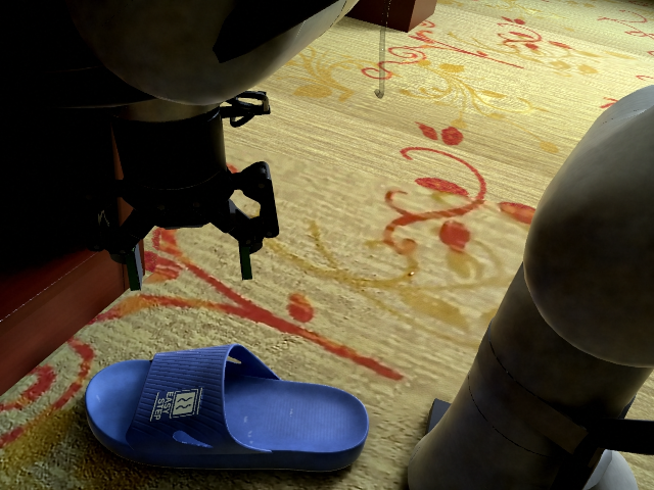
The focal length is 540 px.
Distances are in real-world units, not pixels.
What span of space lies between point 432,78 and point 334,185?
76.9 centimetres

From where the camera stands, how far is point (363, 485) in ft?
1.724

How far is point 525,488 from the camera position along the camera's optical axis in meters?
0.418

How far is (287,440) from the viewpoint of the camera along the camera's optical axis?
0.522 meters

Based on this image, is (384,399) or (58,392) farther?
(384,399)

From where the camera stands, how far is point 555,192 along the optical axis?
10.53 inches

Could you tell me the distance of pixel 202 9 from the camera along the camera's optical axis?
0.609 feet

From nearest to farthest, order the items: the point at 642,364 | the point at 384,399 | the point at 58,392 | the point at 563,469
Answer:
1. the point at 642,364
2. the point at 563,469
3. the point at 58,392
4. the point at 384,399

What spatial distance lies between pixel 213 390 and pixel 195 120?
0.831ft

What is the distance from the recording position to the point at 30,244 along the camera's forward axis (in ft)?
1.961

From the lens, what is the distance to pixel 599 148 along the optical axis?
0.887 ft

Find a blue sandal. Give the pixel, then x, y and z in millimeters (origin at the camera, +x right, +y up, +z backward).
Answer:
(215, 393), at (-101, -135, -489)

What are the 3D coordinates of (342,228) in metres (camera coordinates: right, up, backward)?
(0.026, 0.027, -0.880)

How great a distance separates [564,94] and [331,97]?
2.605 feet

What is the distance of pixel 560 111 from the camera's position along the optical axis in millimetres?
1521

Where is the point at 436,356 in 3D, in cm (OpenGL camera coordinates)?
(13.8, -14.1, -68.0)

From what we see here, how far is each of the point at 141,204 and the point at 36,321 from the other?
23.8cm

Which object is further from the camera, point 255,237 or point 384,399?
point 384,399
